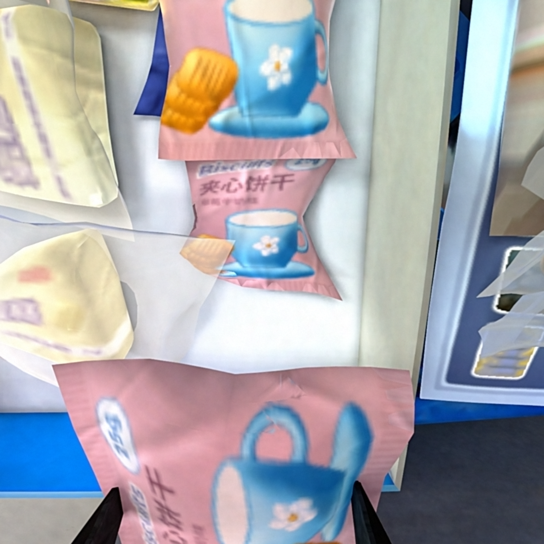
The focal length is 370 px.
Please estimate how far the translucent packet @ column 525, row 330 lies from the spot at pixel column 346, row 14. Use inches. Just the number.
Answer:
6.5
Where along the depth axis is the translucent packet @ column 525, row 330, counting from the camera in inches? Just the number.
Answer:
6.5
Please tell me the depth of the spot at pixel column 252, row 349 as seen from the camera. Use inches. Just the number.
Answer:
8.7
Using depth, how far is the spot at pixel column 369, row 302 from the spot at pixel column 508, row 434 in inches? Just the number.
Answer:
7.0
